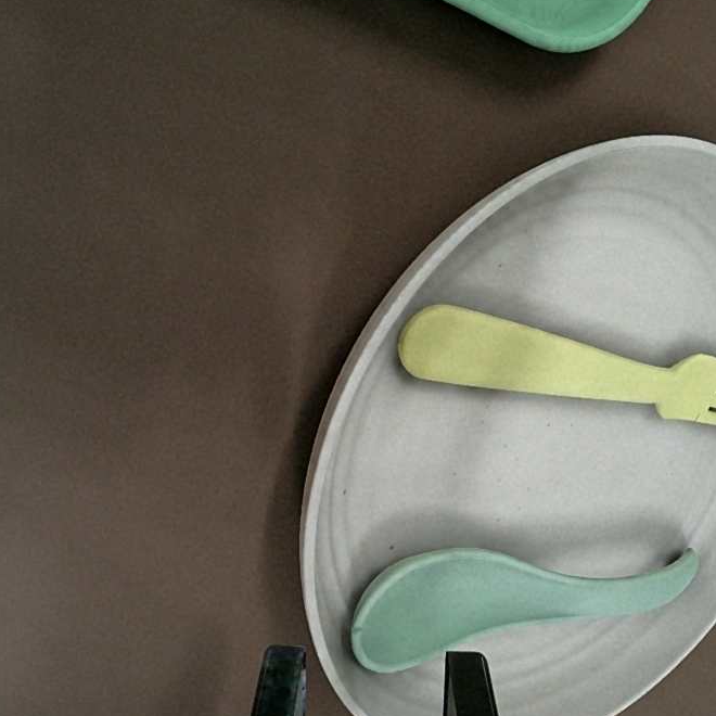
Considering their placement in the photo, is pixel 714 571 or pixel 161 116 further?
pixel 714 571

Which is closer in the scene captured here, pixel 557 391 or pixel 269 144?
pixel 269 144

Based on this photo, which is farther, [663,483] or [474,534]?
[663,483]

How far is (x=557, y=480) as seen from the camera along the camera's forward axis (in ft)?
0.725

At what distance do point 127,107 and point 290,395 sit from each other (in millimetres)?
78

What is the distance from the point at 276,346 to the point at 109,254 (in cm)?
4.6

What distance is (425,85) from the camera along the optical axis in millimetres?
166

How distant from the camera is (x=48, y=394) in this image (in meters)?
0.149

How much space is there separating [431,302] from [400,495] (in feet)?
0.190

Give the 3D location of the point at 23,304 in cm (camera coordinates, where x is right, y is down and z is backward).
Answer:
(-7.0, -1.1, -14.1)

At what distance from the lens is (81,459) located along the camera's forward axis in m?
0.156

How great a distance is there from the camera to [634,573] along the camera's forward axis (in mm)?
256

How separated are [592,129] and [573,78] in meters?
0.017

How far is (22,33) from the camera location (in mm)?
127

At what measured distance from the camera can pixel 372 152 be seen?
0.542 feet

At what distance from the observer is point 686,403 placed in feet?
0.761

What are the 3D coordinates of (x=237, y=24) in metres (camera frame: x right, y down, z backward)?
(-0.026, -0.072, -0.143)

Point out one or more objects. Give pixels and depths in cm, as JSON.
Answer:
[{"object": "yellow fork", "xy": [537, 358], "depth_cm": 18.5}, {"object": "light green spoon", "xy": [435, 606], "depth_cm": 20.8}]
